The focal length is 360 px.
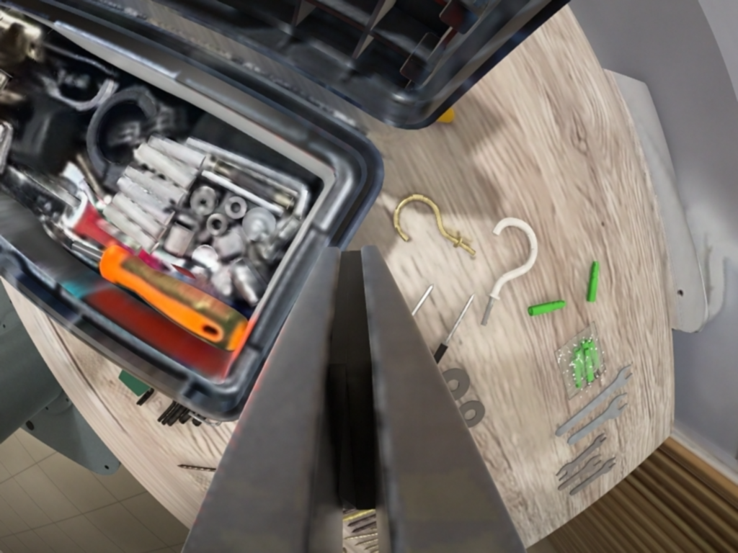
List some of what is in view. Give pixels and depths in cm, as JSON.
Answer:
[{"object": "steel socket", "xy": [246, 277], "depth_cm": 14.6}, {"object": "white wall plug", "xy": [159, 185], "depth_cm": 13.8}]

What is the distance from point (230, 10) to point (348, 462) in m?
0.134

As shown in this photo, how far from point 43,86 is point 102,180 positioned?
0.216ft

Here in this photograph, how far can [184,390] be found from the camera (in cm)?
12.2

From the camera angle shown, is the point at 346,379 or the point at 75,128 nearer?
the point at 346,379

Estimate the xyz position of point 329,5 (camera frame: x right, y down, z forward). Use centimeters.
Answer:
(-1.1, -7.7, 8.3)

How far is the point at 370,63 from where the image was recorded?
0.103 metres

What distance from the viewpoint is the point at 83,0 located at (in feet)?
0.270

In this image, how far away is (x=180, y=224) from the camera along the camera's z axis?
0.150m

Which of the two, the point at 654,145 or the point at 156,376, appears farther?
the point at 654,145

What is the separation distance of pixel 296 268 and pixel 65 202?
0.442ft

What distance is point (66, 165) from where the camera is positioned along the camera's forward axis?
5.25 inches

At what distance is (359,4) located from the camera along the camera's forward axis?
0.086 meters

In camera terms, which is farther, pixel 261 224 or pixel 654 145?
pixel 654 145

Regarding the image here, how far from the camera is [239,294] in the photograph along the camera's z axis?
0.151 m

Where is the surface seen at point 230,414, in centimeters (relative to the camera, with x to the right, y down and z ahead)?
(-5.2, 5.2, 12.3)

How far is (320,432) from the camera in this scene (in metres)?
0.030
